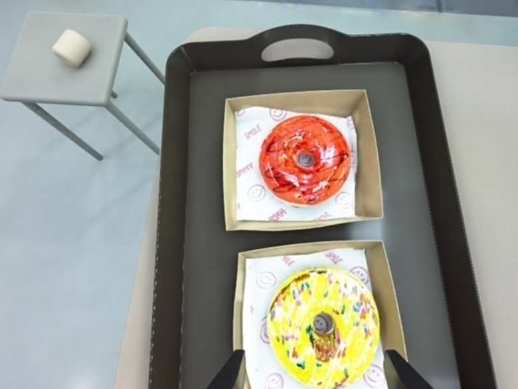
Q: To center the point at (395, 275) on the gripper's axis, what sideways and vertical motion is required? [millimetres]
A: To center the point at (395, 275) on the tool axis, the gripper moves 92 mm to the right and 53 mm down.
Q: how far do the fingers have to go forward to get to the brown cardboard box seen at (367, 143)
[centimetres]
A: Around 19.2 cm to go.
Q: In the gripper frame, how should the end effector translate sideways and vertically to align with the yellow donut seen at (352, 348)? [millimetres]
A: In the tool frame, pointing the fingers straight at the yellow donut seen at (352, 348) calls for a shift of 39 mm to the right and 83 mm down.
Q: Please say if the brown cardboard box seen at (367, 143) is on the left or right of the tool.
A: Right, as far as I can tell.
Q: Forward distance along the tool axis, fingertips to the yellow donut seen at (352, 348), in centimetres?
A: Roughly 8.5 cm ahead of the tips.
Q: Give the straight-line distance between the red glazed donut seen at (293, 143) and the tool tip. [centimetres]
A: My estimate: 19.6 cm.
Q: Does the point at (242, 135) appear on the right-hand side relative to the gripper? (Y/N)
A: N.
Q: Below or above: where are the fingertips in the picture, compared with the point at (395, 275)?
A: In the picture, the fingertips are below the point at (395, 275).
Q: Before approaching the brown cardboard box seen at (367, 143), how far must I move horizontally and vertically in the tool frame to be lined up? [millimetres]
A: Go 66 mm to the right and 69 mm up.
